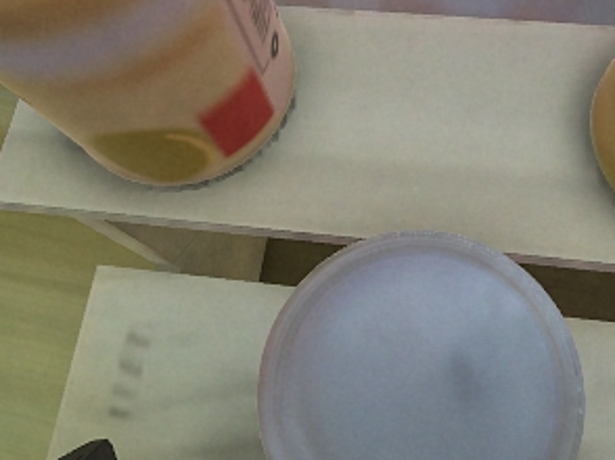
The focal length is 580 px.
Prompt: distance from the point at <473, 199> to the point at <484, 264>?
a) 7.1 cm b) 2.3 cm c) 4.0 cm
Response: c

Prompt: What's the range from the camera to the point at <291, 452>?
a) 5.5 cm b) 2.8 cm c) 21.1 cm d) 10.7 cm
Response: d

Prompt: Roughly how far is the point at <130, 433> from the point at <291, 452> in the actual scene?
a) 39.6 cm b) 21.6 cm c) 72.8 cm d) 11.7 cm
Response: d

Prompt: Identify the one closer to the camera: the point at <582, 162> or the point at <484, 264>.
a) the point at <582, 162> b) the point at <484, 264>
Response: b

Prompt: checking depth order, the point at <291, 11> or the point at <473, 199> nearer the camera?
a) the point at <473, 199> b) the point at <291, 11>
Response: a

